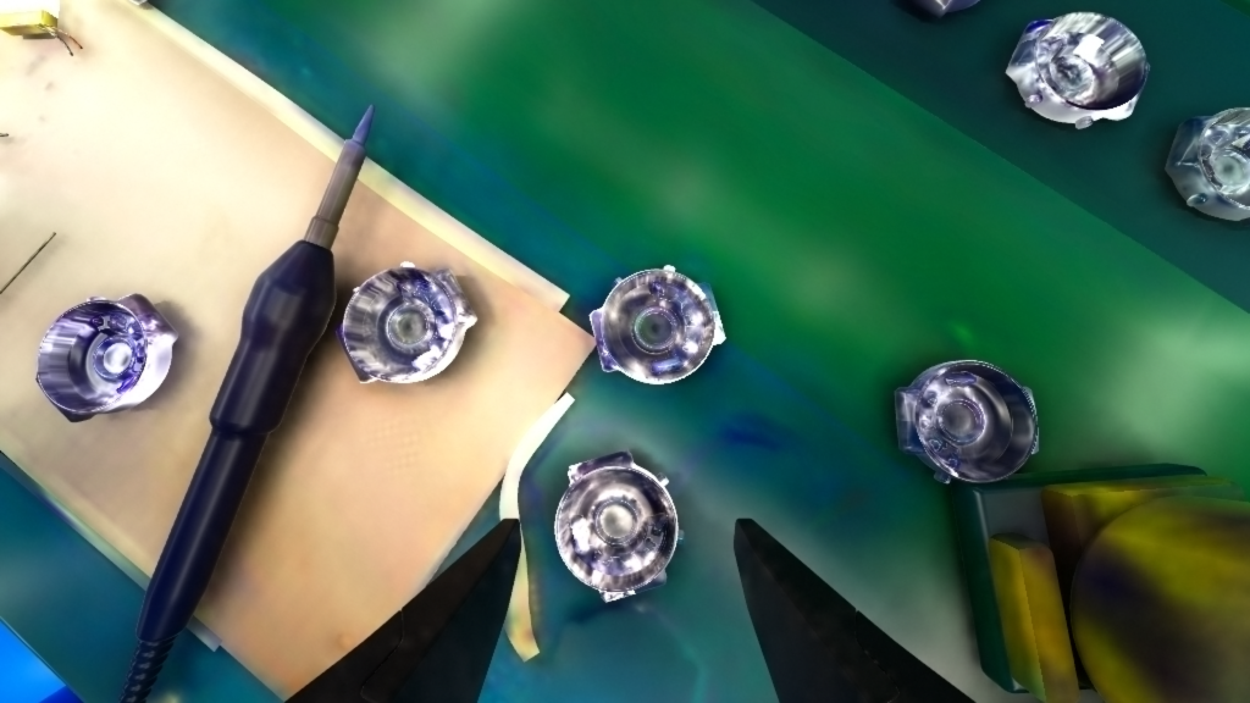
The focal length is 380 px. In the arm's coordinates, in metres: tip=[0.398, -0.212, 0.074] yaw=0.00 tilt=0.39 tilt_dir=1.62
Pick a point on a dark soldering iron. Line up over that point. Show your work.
Dark soldering iron: at (297, 303)
Where the gripper would land: (629, 494)
Offset right in the image ≈ -0.120 m
Offset up in the image ≈ 0.072 m
Image right, in the arm's axes = (cos(yaw), sin(yaw)) = (cos(0.00), sin(0.00)) = (1.000, 0.000)
Image up, in the arm's axes = (-sin(yaw), cos(yaw)) = (0.000, 1.000)
Move = offset right × image right + offset up × image up = -0.120 × (1.000, 0.000) + 0.072 × (0.000, 1.000) = (-0.120, 0.072) m
Goal = tip + move = (0.398, -0.212) + (-0.120, 0.072) = (0.278, -0.140) m
Distance to move = √((-0.120)² + 0.072²) = 0.140 m
Lined up already (within 0.02 m)? 0.140 ≥ 0.02, so no
